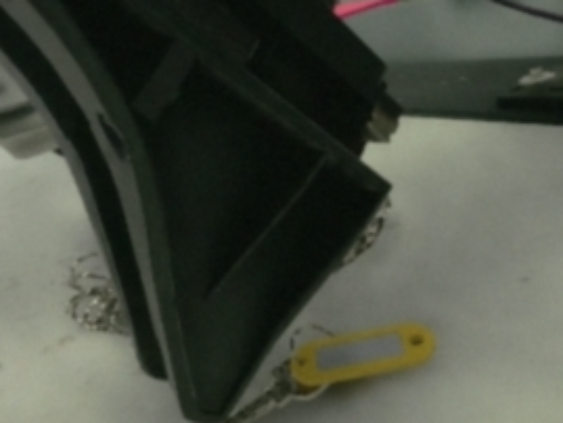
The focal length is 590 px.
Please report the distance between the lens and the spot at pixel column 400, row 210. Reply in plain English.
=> It's roughly 30.2 cm from the lens.
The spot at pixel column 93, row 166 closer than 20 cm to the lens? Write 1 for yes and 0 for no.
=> 1
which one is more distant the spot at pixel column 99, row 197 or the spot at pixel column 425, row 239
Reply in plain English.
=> the spot at pixel column 425, row 239
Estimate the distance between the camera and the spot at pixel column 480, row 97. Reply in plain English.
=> Roughly 43.5 cm.
